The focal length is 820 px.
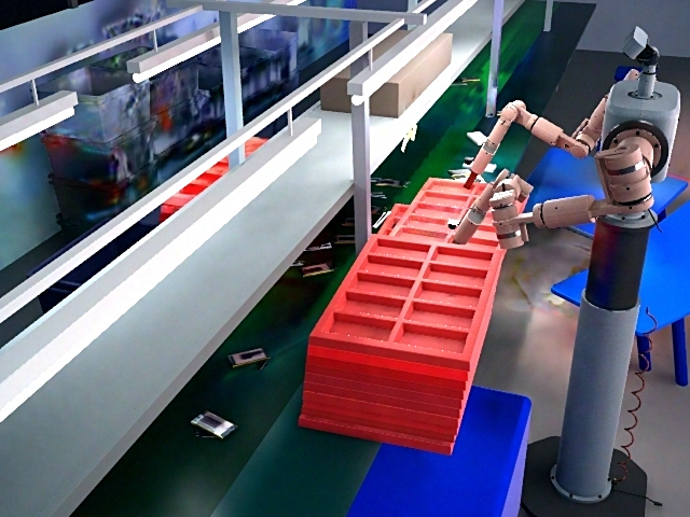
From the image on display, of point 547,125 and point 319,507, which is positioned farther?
point 547,125

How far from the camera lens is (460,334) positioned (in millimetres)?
2028

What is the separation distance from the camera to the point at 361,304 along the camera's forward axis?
7.188 ft

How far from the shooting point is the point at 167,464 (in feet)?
6.60

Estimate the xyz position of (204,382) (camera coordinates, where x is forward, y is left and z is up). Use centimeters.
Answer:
(230.0, 39.3, -34.8)

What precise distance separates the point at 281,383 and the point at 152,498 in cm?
50.9

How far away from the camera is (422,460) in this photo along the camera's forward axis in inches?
94.02

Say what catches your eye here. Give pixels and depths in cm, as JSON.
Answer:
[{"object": "red tray", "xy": [345, 418], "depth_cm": 209.5}, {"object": "grey post", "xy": [234, 96], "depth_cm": 247.0}, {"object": "battery pack", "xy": [258, 355], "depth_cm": 239.2}]

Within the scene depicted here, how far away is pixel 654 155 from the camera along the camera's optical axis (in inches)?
84.06

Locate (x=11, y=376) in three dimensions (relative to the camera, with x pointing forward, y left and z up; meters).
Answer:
(0.931, 0.377, -0.134)

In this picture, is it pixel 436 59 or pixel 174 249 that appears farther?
pixel 436 59

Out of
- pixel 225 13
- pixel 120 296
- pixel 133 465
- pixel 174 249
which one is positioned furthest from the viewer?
pixel 225 13

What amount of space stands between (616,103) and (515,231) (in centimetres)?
43.2

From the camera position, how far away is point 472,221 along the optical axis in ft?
8.24

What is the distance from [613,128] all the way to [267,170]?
108.3 cm

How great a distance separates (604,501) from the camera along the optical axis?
2855 millimetres

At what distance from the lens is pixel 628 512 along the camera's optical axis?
281.0cm

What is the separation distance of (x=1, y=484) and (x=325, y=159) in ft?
4.96
